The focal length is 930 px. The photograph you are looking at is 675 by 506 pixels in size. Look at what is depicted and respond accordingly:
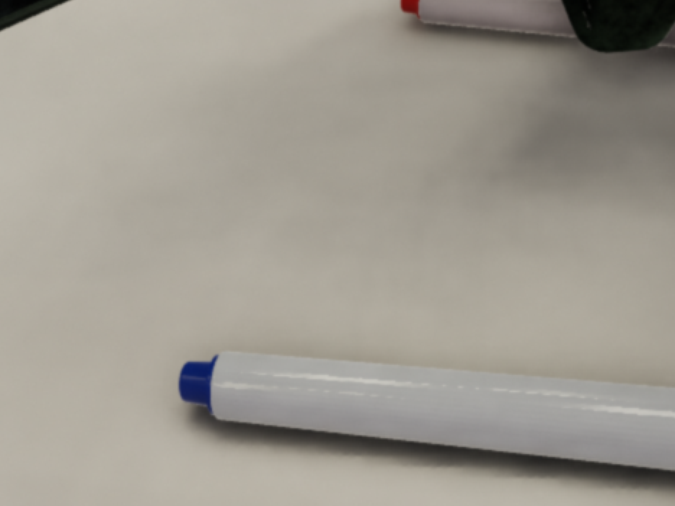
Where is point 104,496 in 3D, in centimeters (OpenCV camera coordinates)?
(-2.9, 3.1, 11.5)

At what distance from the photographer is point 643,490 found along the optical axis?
0.112 m

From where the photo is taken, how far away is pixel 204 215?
0.530 ft

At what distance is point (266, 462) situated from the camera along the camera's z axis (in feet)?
0.388

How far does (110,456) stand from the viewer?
0.120 m

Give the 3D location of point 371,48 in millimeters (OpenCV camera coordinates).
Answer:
(7, -45, 205)

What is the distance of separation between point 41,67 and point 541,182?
0.123 metres

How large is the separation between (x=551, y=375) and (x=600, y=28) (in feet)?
0.235

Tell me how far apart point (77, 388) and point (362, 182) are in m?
0.063

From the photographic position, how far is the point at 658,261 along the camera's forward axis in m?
0.143

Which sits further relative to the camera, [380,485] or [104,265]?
[104,265]

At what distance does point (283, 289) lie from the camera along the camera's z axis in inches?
5.68

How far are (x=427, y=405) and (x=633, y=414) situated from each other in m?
0.022

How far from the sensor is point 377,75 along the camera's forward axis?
19.5 centimetres

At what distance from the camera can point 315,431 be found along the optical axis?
0.122 m

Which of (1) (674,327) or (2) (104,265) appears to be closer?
(1) (674,327)

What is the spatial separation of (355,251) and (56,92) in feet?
0.306

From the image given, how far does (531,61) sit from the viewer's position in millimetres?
193

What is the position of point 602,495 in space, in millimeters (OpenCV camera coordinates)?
(29, 27, 112)

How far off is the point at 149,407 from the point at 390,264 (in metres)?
0.044
